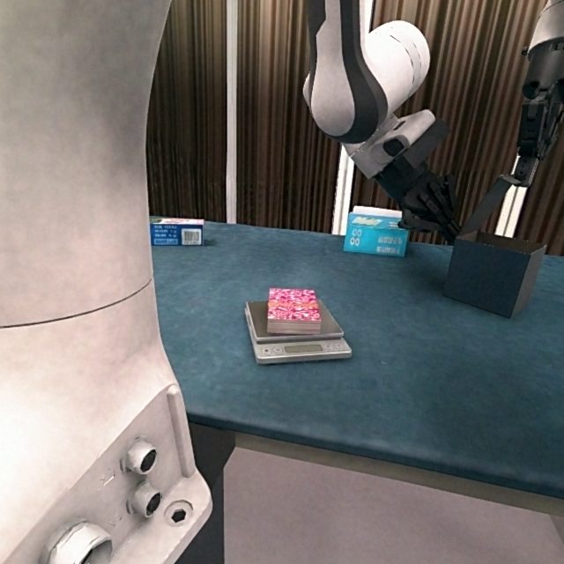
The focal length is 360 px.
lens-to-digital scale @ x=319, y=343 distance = 40.9 cm
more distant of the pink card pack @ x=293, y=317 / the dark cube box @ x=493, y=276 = the dark cube box
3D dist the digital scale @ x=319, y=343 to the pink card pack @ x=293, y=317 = 4.2 cm
